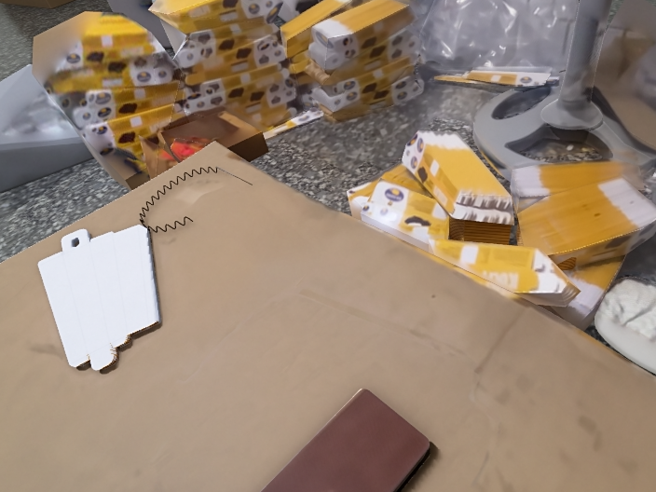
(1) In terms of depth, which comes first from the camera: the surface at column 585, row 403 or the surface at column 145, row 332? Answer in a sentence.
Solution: Between the surface at column 585, row 403 and the surface at column 145, row 332, the one closer to the camera is the surface at column 585, row 403.
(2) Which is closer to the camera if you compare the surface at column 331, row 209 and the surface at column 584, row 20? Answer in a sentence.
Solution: Out of the surface at column 331, row 209 and the surface at column 584, row 20, closest to the camera is the surface at column 331, row 209.
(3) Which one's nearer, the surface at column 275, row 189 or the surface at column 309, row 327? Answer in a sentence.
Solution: When the surface at column 275, row 189 and the surface at column 309, row 327 are compared by distance to the camera, the closer is the surface at column 309, row 327.
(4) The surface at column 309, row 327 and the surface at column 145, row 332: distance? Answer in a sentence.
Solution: In the real scene, the surface at column 309, row 327 and the surface at column 145, row 332 are separated by 7.7 in, point to point.
